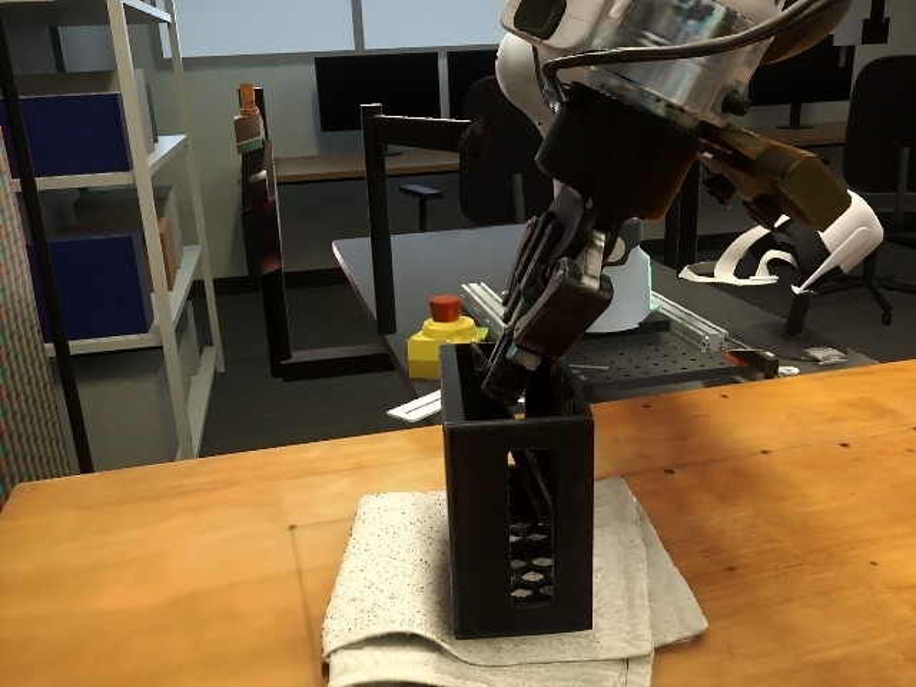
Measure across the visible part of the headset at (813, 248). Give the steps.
True span ~ 20.4 cm
Endpoints: (722, 281), (881, 224)
Span in pixels = sqrt((881 - 722)**2 + (281 - 224)**2) = 169 px
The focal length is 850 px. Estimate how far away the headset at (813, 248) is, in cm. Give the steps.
Depth = focal length * true span / span in pixels = 850 * 20.4 / 169 = 102.6 cm
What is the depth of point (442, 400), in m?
0.470
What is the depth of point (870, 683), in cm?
44.7
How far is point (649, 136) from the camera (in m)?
0.406
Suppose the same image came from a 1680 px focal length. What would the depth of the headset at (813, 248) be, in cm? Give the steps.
Depth = focal length * true span / span in pixels = 1680 * 20.4 / 169 = 202.8 cm
